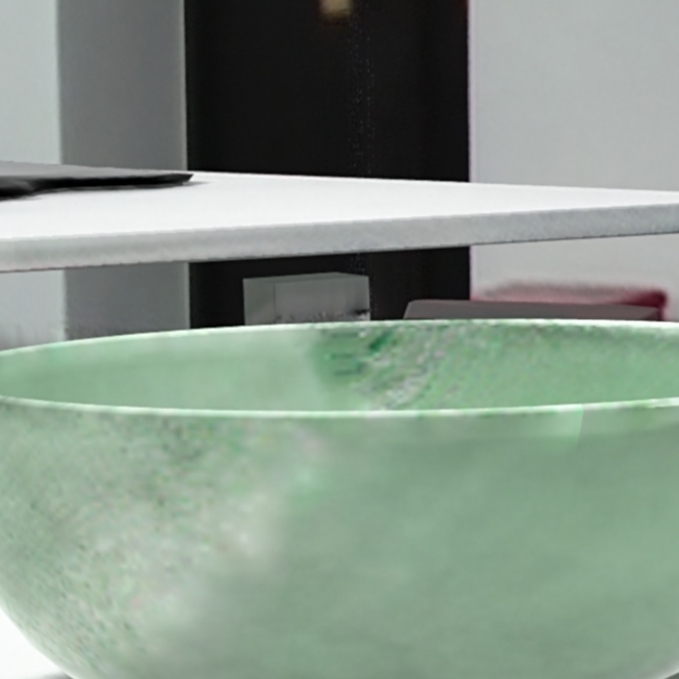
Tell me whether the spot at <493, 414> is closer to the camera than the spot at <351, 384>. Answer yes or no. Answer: Yes
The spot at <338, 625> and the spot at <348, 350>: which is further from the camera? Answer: That would be the spot at <348, 350>.
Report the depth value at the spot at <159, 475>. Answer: Somewhere near 45 centimetres.
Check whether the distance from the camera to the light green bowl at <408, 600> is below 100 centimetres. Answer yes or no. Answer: Yes
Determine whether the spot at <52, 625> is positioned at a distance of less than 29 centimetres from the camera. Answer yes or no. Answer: No
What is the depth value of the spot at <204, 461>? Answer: Somewhere near 44 centimetres.
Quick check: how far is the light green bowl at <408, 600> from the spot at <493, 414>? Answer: Somewhere around 3 centimetres.
